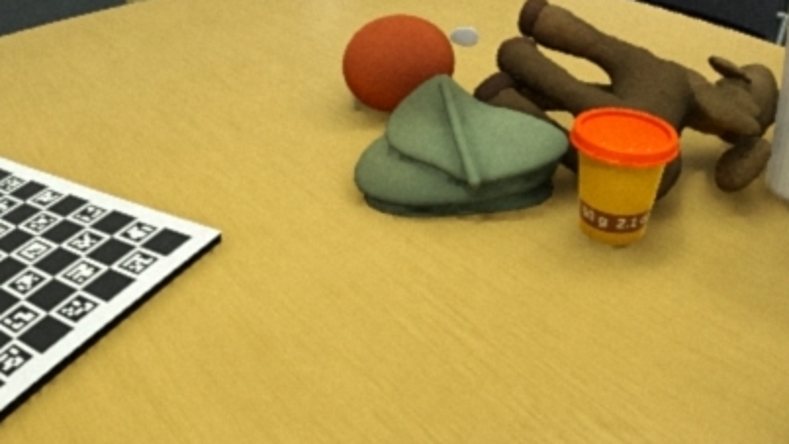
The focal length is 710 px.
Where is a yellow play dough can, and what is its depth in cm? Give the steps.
Pixel: (603, 192)
Opposite edges: (579, 195), (651, 207)
Size in the image = sqrt((651 - 579)**2 + (207 - 195)**2) = 73 px
Physical size ~ 3.8 cm
Distance from the camera = focal length * physical size / size in the image = 710 * 3.8 / 73 = 37.0 cm
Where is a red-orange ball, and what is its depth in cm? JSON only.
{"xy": [386, 61], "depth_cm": 47.0}
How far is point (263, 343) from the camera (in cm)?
29.6
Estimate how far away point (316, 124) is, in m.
0.49
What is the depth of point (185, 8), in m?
0.80
